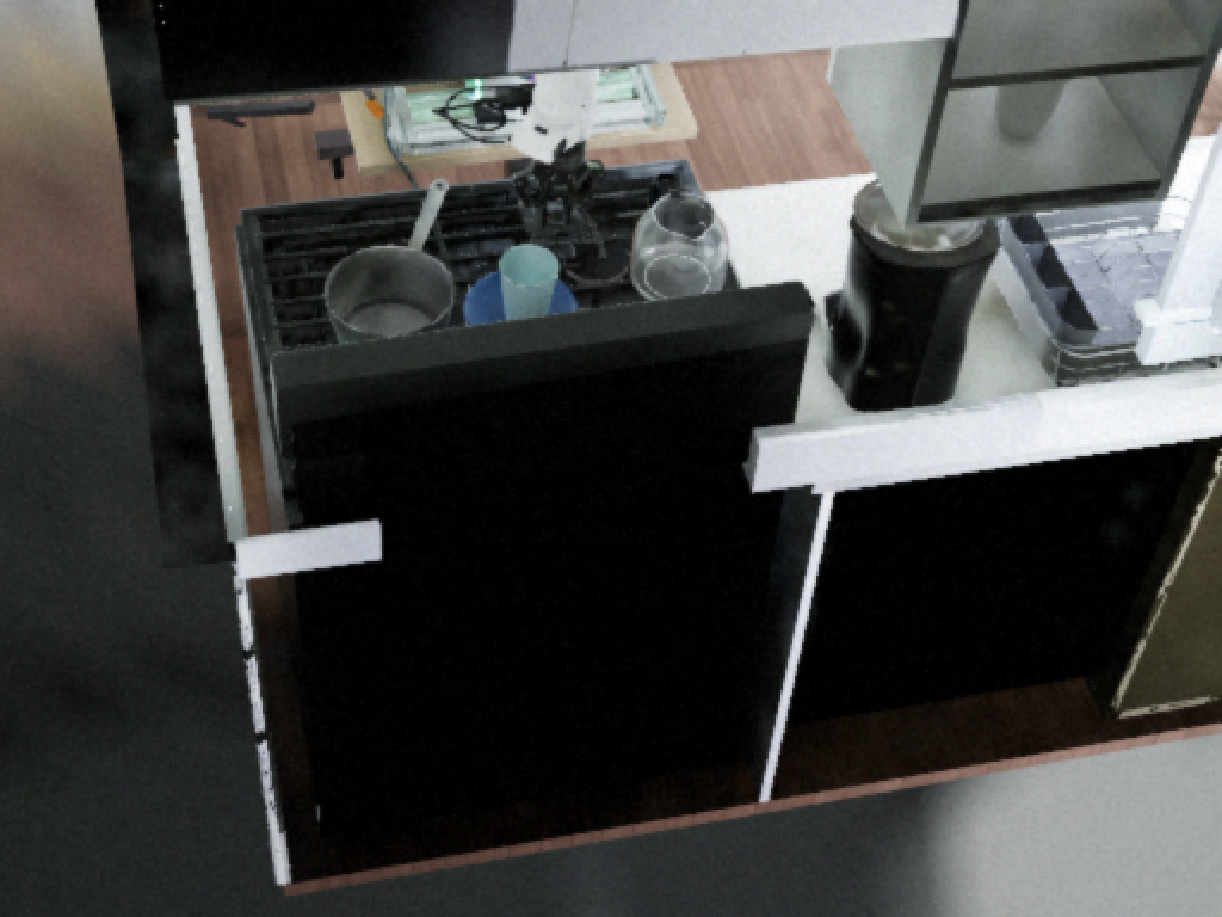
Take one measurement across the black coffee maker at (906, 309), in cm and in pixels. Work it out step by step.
Actual size ≈ 19.8 cm
Endpoints: (840, 289), (968, 328)
Size in the image = √((968 − 840)² + (328 − 289)²) = 134 px
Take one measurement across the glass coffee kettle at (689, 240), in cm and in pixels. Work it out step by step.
Actual size ≈ 14.8 cm
Endpoints: (634, 234), (730, 246)
Size in the image = √((730 − 634)² + (246 − 234)²) = 97 px
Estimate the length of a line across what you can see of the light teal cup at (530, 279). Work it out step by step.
Actual size ≈ 8.3 cm
Endpoints: (501, 284), (558, 276)
Size in the image = √((558 − 501)² + (284 − 276)²) = 58 px
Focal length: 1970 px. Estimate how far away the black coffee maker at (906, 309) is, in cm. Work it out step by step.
Distance from the camera = focal length × actual size / size in the image = 1970 × 19.8 / 134 = 291.1 cm
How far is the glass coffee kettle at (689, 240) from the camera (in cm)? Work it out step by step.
Distance from the camera = focal length × actual size / size in the image = 1970 × 14.8 / 97 = 300.6 cm
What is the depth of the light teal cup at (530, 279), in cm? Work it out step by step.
Distance from the camera = focal length × actual size / size in the image = 1970 × 8.3 / 58 = 281.9 cm
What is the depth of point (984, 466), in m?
2.978
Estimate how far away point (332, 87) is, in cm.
218.7
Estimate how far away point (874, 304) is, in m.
2.839
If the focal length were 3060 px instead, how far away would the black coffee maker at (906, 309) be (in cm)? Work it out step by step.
Distance from the camera = focal length × actual size / size in the image = 3060 × 19.8 / 134 = 452.1 cm
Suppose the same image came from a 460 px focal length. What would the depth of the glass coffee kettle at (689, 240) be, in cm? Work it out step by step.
Distance from the camera = focal length × actual size / size in the image = 460 × 14.8 / 97 = 70.2 cm
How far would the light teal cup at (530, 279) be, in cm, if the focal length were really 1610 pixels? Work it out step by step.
Distance from the camera = focal length × actual size / size in the image = 1610 × 8.3 / 58 = 230.4 cm
